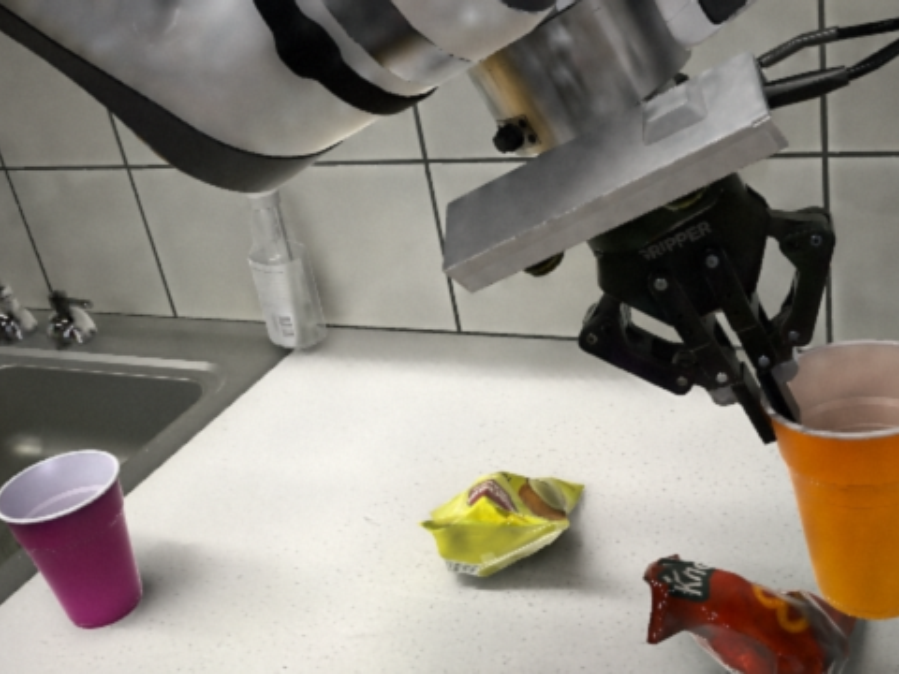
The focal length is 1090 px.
How long do you think the purple plastic cup at (38, 512) is?
Answer: Roughly 13.5 cm.
Give your best guess for how wide the yellow snack bag at (529, 512) is.
Answer: Roughly 7.1 cm.
From the camera, how far is the clear pump bottle at (276, 238)?
Answer: Roughly 118.0 cm.
I'm about to grab the purple plastic cup at (38, 512). How wide is it?
Answer: Roughly 7.4 cm.
